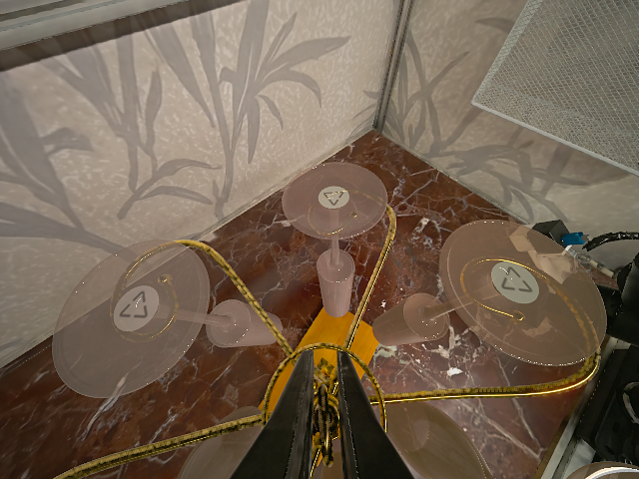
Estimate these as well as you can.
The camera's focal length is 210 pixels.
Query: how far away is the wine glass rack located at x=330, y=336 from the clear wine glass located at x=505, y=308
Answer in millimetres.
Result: 328 mm.
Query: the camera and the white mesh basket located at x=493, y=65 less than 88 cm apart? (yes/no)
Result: Yes.
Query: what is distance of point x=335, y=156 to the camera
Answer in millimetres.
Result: 642 mm.
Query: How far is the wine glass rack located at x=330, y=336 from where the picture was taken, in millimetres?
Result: 384 mm.
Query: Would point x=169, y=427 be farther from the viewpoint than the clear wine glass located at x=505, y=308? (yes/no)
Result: Yes.
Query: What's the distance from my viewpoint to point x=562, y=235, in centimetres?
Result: 26.0 cm.
